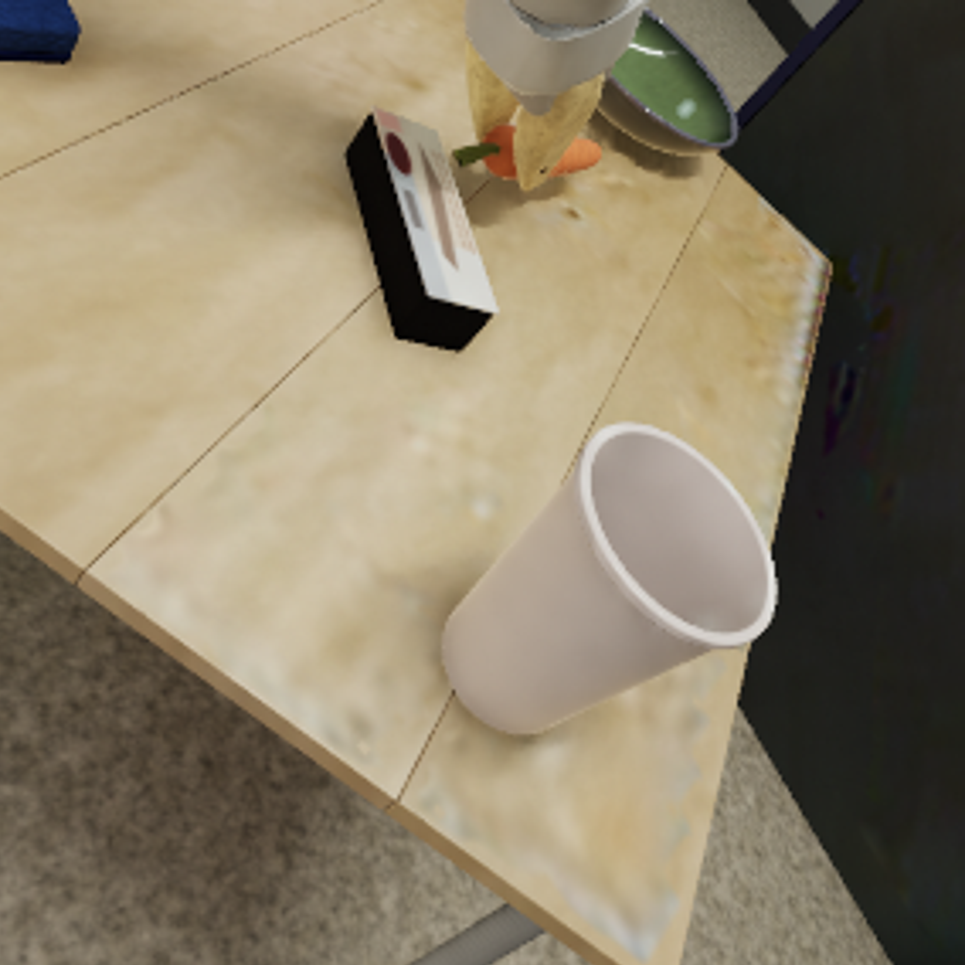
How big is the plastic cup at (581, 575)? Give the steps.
Actual size ≈ 14.9 cm
Endpoints: (441, 635), (747, 505)
Apparent size = sqrt((747 - 441)^2 + (635 - 505)^2) = 332 px
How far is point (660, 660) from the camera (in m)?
0.403
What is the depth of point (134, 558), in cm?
40.5
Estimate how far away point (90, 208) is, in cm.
49.0
